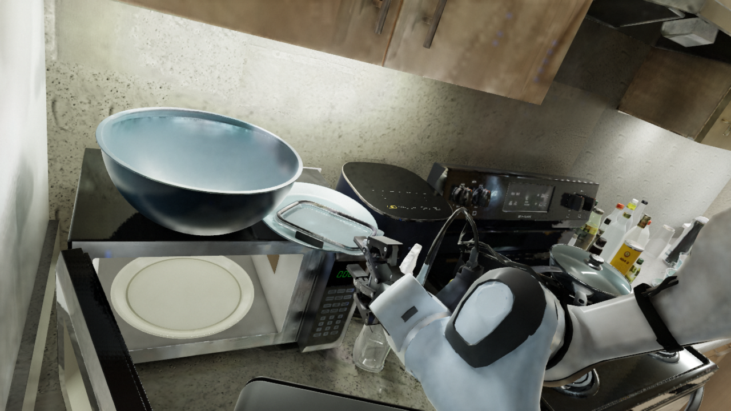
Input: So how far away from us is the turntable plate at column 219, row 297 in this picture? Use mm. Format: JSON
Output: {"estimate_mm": 857}
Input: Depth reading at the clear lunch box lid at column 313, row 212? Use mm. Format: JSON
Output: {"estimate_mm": 789}
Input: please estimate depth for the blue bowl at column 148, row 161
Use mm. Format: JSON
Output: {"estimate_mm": 696}
